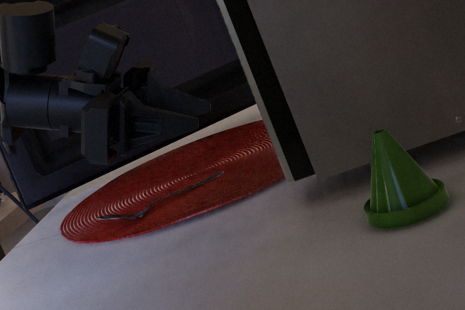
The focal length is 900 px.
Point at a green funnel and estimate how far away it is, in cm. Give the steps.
Position in the image: (402, 191)
Edge pixels: (366, 216), (416, 162)
Size in pixels = sqrt((416 - 366)^2 + (216 - 162)^2) = 74 px
True size ≈ 5.9 cm
Distance = focal length * true size / size in pixels = 900 * 5.9 / 74 = 71.8 cm
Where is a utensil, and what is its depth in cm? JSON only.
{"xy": [138, 214], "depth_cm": 101.9}
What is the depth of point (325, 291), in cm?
63.9
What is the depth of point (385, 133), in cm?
71.6
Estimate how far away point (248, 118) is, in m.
1.331
